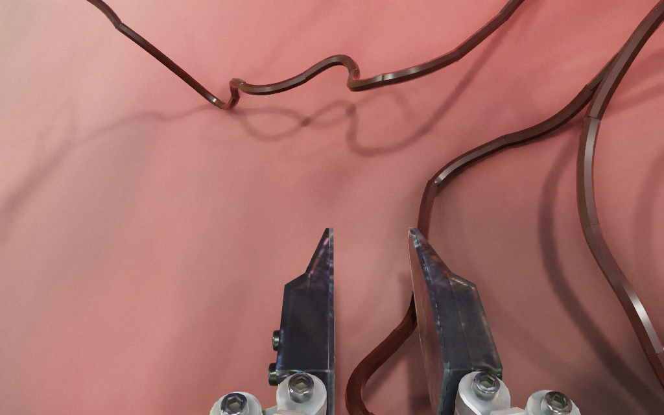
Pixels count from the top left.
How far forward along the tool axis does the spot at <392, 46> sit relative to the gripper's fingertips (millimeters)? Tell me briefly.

Roughly 117 mm ahead of the tips.

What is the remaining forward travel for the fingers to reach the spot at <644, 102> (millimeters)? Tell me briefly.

33 mm along the approach axis.

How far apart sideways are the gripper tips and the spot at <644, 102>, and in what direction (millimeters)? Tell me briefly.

From here, 93 mm to the right.

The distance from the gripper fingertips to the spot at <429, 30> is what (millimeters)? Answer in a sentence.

The gap is 121 mm.

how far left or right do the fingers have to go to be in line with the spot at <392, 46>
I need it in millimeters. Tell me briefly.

Roughly 17 mm to the right for the spot at <392, 46>.

